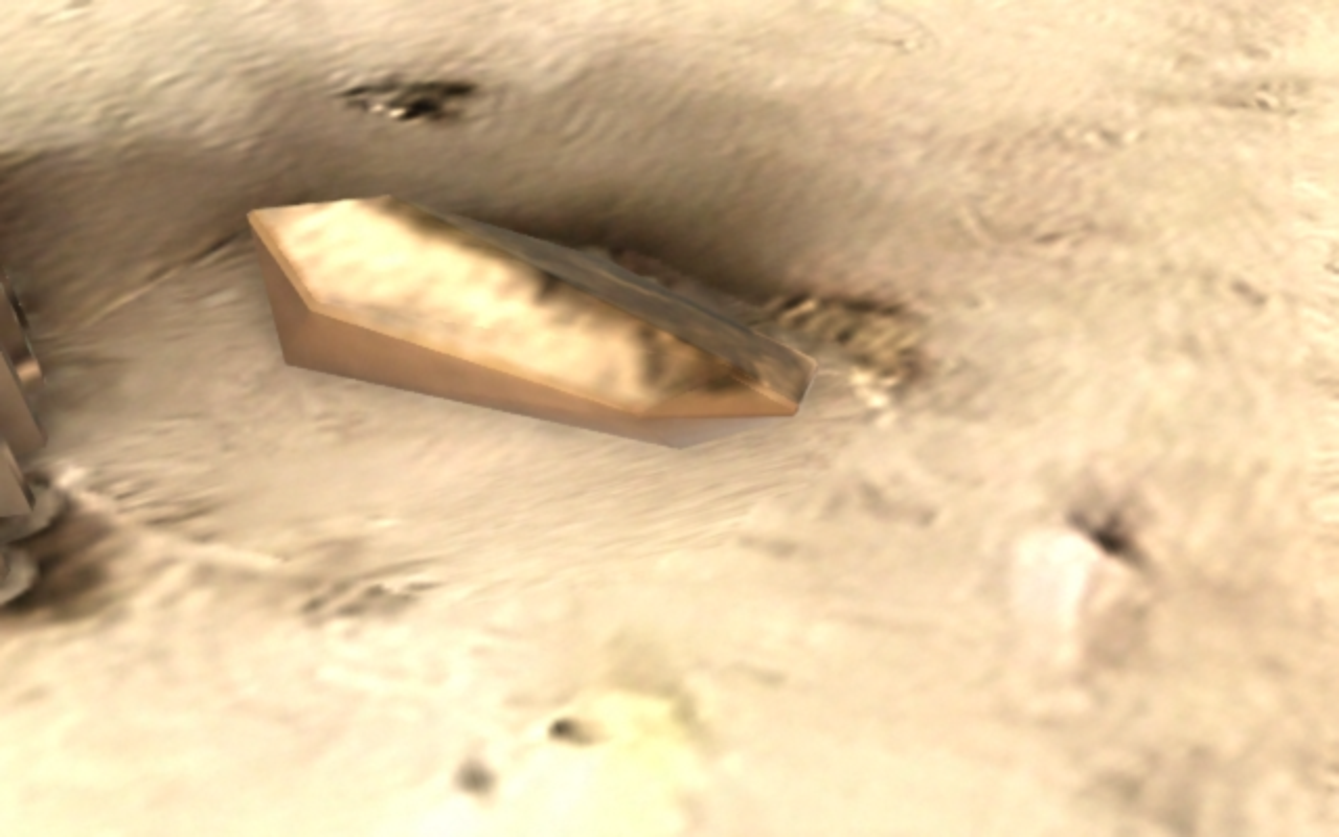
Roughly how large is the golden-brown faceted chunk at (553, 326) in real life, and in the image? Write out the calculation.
Physical size ≈ 21.9 cm
Edge pixels: (259, 263), (813, 382)
Size in pixels = √((813 - 259)² + (382 - 263)²) = 567 px
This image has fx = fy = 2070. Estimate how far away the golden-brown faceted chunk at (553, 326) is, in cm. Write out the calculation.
Distance = focal length × physical size / size in pixels = 2070 × 21.9 / 567 = 80.0 cm
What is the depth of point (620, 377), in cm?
75.2
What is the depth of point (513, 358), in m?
0.760
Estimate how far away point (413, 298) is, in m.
0.778
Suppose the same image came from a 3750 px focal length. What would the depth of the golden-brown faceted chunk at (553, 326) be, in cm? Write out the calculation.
Distance = focal length × physical size / size in pixels = 3750 × 21.9 / 567 = 144.8 cm
